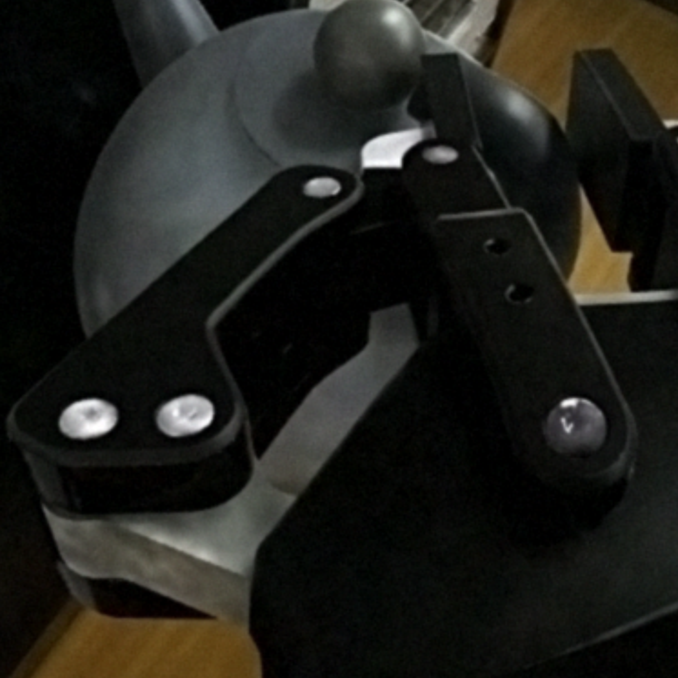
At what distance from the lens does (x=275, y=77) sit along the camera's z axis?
0.583ft

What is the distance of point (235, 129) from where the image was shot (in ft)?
0.572

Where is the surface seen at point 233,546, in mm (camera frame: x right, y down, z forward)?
(-10, 19, 84)

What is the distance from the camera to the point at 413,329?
13.0cm

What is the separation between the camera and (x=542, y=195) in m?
0.157

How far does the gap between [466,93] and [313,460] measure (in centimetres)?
8.5

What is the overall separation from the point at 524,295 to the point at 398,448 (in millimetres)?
22

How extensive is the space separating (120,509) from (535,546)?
3.9 cm

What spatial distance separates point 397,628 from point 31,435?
0.128 ft

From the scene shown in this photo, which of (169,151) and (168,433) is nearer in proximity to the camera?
(168,433)

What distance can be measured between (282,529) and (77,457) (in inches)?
0.82

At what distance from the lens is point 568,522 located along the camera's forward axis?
7.4 cm

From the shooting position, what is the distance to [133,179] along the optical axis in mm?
184

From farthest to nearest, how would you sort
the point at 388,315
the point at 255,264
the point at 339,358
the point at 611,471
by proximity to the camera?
the point at 388,315, the point at 339,358, the point at 255,264, the point at 611,471

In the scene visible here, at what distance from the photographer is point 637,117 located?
136mm

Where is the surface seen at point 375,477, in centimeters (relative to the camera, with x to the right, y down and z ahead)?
(0.3, 1.3, 8.2)

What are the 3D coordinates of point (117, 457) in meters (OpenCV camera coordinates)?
(-0.021, 0.011, 0.083)

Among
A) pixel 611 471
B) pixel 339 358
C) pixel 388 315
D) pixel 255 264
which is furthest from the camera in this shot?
pixel 388 315

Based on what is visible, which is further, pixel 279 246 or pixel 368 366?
pixel 368 366

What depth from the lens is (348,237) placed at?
11.9 cm

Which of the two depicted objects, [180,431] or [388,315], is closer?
[180,431]

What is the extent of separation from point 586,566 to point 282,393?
5.2cm

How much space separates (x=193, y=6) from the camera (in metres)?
0.204
